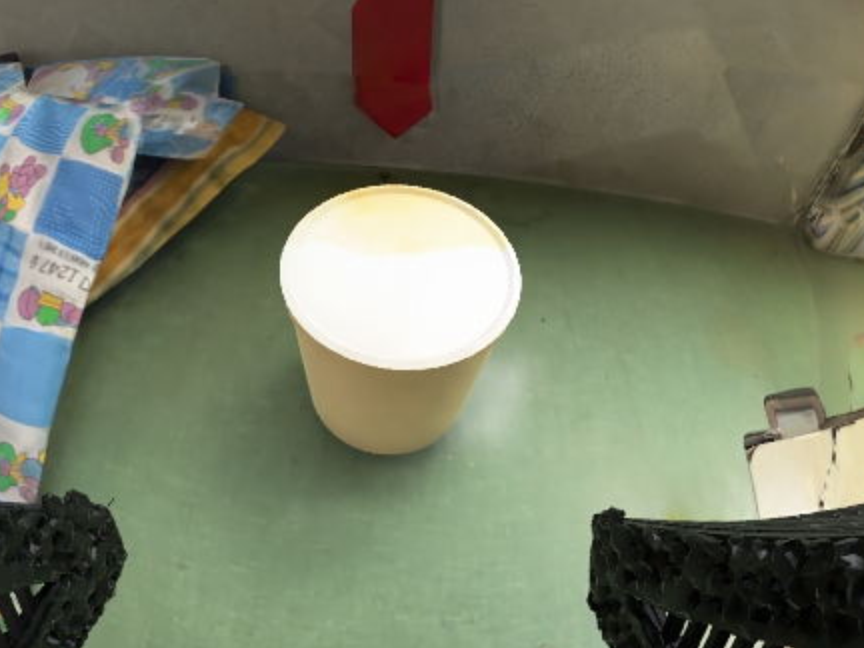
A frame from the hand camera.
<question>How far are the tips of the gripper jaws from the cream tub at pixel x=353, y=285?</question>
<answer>0.093 m.</answer>
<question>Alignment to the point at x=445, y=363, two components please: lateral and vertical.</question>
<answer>0.026 m right, then 0.029 m up.</answer>
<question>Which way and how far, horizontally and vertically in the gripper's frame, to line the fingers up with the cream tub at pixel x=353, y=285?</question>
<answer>0.002 m left, then 0.052 m up.</answer>
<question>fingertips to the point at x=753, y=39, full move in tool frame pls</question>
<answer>0.290 m right, then 0.235 m up, then 0.127 m forward.</answer>
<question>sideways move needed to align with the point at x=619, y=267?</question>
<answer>0.182 m right.</answer>
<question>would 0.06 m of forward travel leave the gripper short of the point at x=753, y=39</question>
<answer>Yes.</answer>
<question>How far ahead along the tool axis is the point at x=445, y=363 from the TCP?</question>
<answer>0.058 m.</answer>
